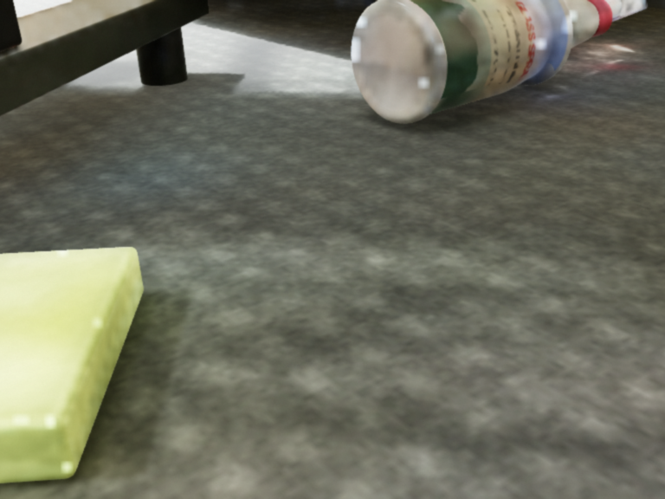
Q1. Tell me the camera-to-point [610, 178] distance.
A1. Approx. 424 mm.

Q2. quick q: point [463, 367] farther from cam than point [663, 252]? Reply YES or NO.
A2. NO.

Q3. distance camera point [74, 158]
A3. Approx. 490 mm.

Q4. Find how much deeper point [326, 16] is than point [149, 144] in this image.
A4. Approx. 429 mm.

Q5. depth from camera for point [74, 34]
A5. Approx. 462 mm.

